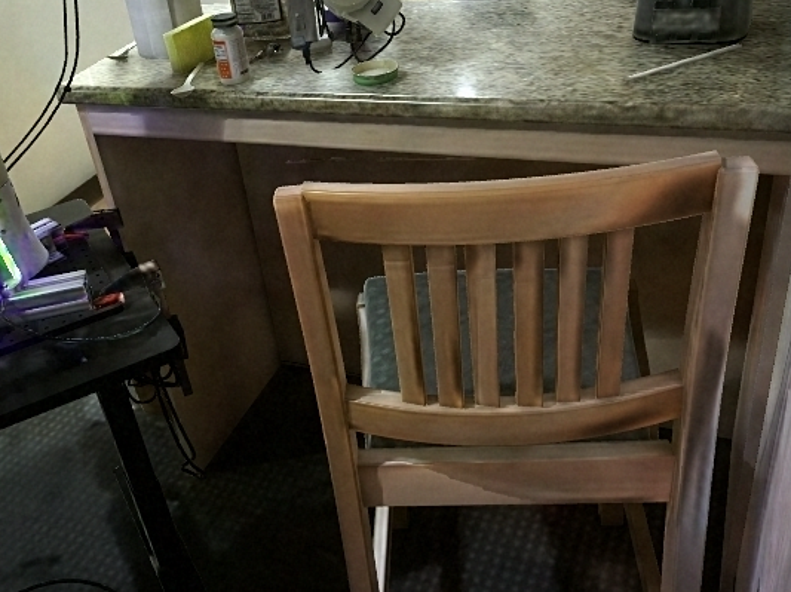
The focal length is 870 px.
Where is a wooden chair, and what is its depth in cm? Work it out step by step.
Location: (459, 432)
Endpoints: (317, 400), (725, 369)
Size in pixels = sqrt((725 - 317)**2 + (400 - 369)**2) = 409 px
Actual size ~ 47.7 cm
Distance from the camera = focal length * actual size / size in pixels = 870 * 47.7 / 409 = 101.5 cm
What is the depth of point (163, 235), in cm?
181.4
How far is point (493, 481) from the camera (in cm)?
115.5
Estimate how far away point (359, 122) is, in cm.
134.1
